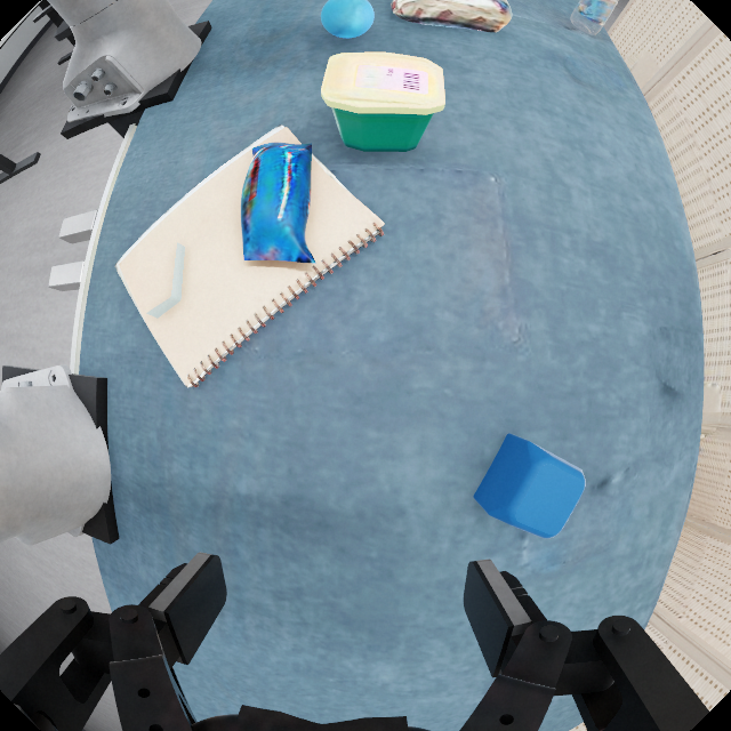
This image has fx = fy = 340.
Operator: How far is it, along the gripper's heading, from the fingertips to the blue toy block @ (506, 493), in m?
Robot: 0.110
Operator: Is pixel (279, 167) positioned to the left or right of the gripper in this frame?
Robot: left
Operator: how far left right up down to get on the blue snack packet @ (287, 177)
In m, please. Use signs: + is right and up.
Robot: [-0.052, +0.221]
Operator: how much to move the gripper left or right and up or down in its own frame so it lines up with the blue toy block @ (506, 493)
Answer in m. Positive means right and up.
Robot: [+0.107, -0.015]
